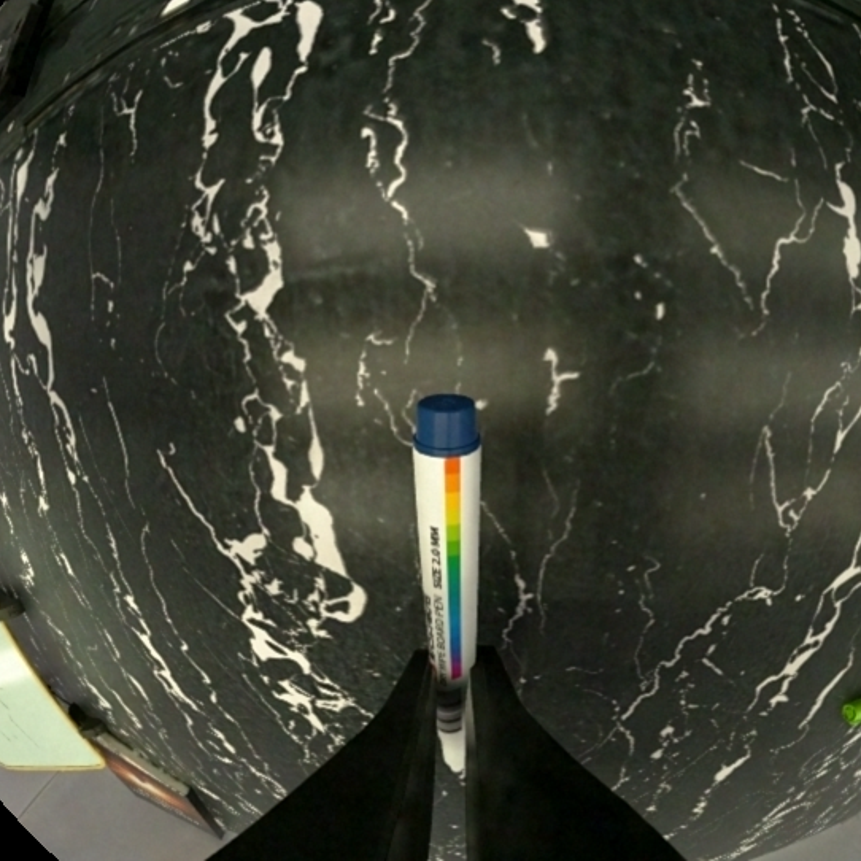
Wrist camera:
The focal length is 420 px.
- what's the forward distance to the book from the fingertips along the tool axis
Give it in metres.
- 0.144 m.
- I need to line up with the book. How far sideways? Give it in metres.
- Approximately 0.288 m to the left.
